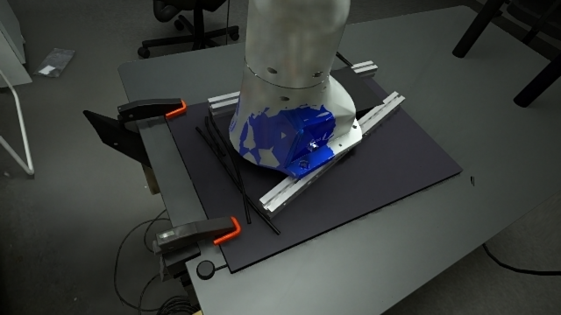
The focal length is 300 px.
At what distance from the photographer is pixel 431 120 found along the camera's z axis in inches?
25.00

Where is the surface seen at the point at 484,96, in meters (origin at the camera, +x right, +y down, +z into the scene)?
(0.485, -0.145, 0.716)

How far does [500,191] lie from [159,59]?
2.306ft

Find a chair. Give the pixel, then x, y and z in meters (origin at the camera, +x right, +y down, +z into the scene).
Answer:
(169, 7), at (-0.497, -0.674, 1.348)

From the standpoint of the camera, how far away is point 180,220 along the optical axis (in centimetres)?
42.3

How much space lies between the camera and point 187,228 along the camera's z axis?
0.365 m

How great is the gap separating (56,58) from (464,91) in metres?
1.993

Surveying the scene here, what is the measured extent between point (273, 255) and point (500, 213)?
40.2cm

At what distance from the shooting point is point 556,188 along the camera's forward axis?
0.569 metres

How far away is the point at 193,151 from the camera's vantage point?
1.579 feet

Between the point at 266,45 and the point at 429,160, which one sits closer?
the point at 266,45

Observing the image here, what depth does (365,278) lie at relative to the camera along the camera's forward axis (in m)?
0.412

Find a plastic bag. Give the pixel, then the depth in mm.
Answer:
[63,56], 1702 mm

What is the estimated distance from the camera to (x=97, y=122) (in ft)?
1.561

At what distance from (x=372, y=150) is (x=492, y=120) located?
0.336 meters

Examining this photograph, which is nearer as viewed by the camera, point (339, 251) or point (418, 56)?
point (339, 251)

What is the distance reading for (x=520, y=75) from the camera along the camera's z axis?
0.799 meters

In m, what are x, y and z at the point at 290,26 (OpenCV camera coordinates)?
(0.010, -0.127, 0.293)

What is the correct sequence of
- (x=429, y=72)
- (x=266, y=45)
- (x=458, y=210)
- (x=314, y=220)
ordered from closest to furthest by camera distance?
(x=266, y=45)
(x=314, y=220)
(x=458, y=210)
(x=429, y=72)
